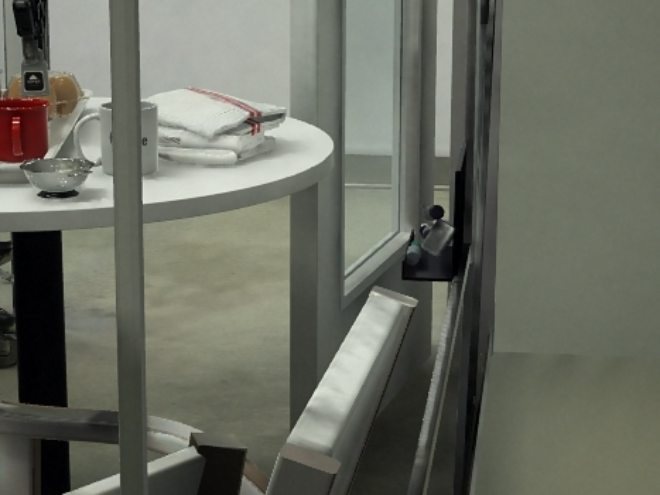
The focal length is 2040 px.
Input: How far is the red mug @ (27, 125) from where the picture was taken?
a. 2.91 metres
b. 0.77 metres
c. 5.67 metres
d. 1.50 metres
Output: a. 2.91 metres
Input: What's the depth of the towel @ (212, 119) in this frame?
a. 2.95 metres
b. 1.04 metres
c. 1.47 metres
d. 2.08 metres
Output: a. 2.95 metres
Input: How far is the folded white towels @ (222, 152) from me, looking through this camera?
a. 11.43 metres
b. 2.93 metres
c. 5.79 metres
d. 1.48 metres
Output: b. 2.93 metres
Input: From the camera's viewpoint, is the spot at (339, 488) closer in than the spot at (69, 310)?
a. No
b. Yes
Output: b. Yes
